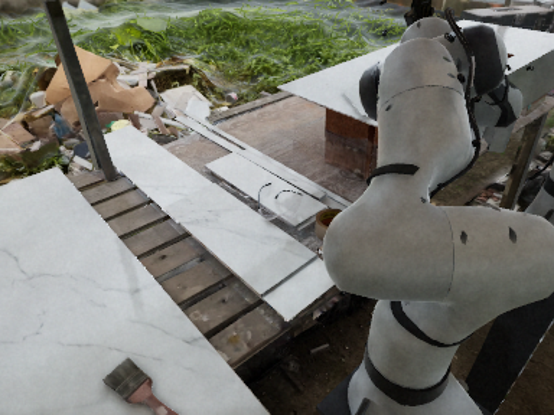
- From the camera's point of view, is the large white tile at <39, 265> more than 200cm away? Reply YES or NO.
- NO
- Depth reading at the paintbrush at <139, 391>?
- 81.7cm
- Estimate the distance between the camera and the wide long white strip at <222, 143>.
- 162.4cm
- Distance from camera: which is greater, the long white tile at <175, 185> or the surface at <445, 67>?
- the long white tile at <175, 185>
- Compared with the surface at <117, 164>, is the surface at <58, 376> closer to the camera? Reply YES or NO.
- YES
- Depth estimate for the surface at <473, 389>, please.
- 137.8cm
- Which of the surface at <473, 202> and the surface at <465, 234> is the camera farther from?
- the surface at <473, 202>
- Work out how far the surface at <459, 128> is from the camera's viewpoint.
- 47.4cm
